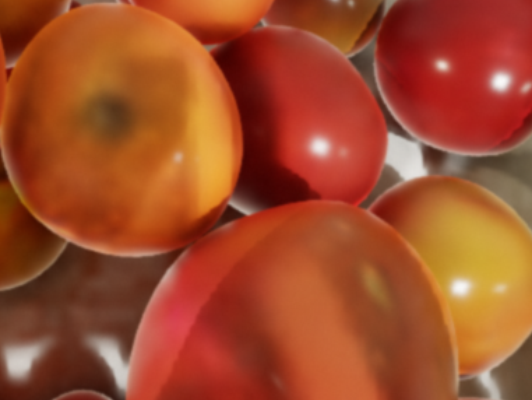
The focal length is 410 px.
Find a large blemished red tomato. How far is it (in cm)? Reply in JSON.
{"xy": [257, 350], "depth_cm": 6.0}
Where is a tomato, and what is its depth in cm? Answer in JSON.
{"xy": [133, 125], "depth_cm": 8.2}
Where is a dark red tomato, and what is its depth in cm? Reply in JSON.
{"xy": [481, 81], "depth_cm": 15.3}
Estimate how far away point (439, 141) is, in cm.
17.6
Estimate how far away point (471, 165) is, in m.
0.20
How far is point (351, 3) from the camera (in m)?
0.18
